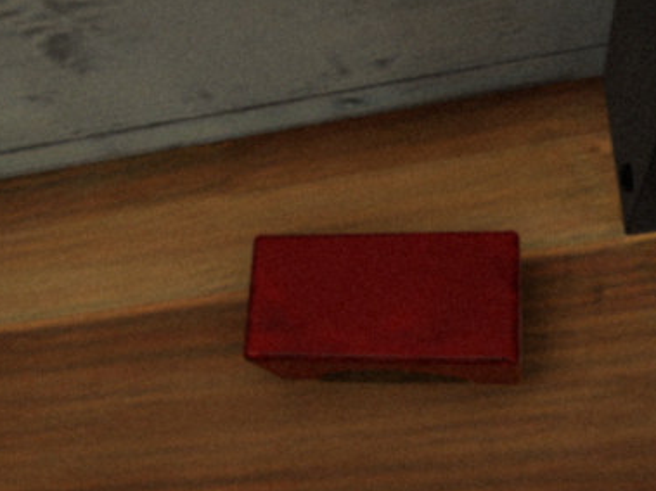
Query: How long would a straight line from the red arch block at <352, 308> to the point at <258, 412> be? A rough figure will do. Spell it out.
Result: Five centimetres.
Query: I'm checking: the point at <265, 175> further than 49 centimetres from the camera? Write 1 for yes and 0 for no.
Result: 0
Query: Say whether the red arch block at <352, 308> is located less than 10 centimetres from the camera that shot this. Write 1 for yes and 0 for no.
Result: 0
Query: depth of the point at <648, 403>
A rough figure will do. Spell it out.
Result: Eighteen centimetres.
